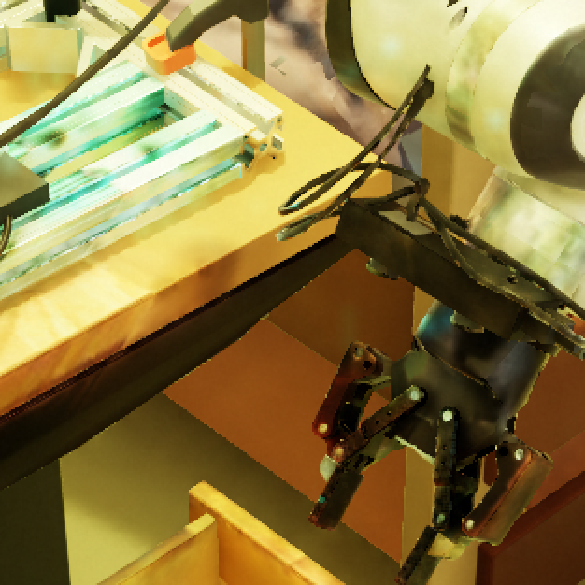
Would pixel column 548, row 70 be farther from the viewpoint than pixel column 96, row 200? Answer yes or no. No
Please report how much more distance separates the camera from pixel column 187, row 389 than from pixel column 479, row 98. ~1.17 m
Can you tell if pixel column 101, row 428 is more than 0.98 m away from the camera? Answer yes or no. Yes
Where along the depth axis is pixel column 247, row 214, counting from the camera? ~1.57 m
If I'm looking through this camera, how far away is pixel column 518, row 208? ~1.35 m
